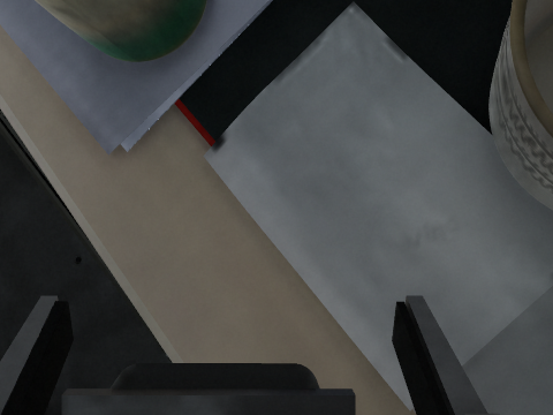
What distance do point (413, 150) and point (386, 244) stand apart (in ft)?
0.121

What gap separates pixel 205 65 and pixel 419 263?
0.118 m

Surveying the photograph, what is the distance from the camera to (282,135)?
0.257 meters

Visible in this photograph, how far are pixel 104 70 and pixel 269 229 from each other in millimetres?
102

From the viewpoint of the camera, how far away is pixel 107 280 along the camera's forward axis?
2.207ft

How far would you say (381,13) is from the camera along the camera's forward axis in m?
0.255

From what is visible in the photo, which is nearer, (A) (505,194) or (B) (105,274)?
(A) (505,194)

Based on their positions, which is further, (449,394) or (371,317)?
(371,317)

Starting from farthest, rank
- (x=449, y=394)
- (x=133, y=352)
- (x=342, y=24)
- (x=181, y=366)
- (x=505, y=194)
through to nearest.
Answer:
(x=133, y=352) → (x=342, y=24) → (x=505, y=194) → (x=449, y=394) → (x=181, y=366)

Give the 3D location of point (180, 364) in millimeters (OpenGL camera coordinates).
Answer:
(-11, -18, -75)

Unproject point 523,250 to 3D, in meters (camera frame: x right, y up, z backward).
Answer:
(0.087, -0.015, -0.232)

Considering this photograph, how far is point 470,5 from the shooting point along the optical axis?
0.248 metres

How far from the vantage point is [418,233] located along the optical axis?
0.241 metres

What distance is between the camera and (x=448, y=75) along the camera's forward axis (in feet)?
0.808

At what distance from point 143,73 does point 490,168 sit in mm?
145

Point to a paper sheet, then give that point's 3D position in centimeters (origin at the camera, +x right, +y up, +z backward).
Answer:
(151, 119), at (-5.3, 3.7, -27.2)

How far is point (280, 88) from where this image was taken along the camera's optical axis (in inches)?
10.22

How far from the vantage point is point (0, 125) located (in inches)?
29.29
